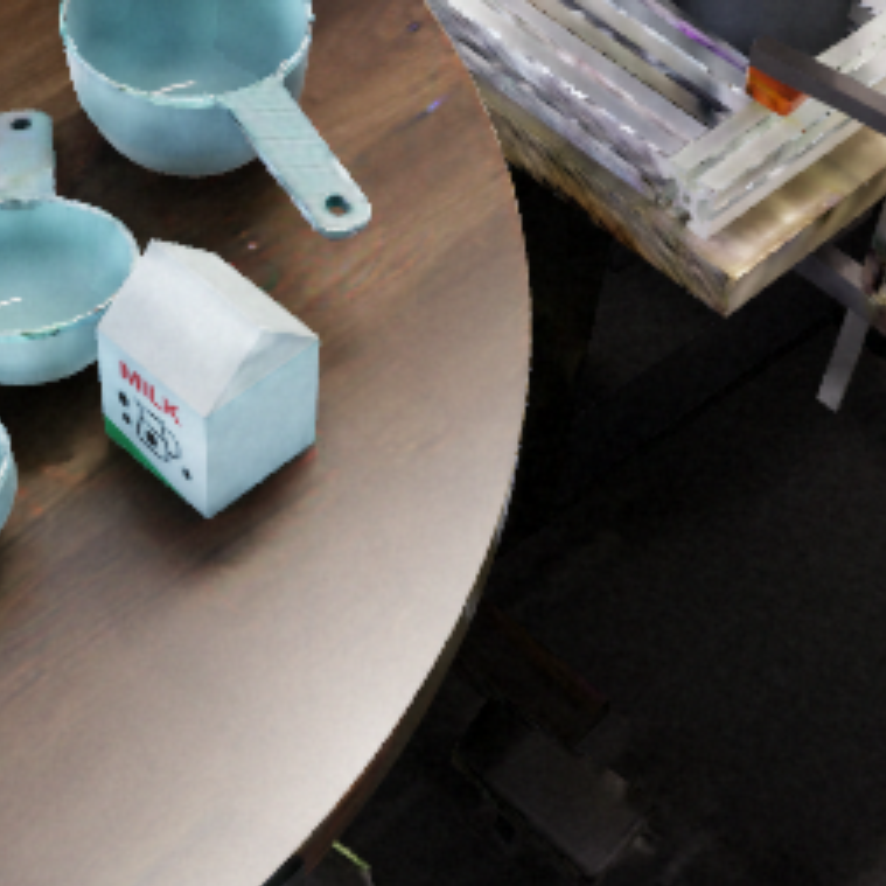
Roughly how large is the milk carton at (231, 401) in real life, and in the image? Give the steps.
Actual span ≈ 8.3 cm
Edge pixels: (110, 304), (297, 454)
Span in the image = √((297 − 110)² + (454 − 304)²) = 240 px
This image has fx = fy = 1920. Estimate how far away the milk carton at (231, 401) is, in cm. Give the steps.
Distance from the camera = focal length × actual span ÷ span in the image = 1920 × 8.3 ÷ 240 = 66.4 cm
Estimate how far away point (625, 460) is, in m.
1.95
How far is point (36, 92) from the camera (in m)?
0.75
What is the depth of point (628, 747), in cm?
187.0
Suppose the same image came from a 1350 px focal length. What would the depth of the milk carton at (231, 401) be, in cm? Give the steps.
Distance from the camera = focal length × actual span ÷ span in the image = 1350 × 8.3 ÷ 240 = 46.7 cm
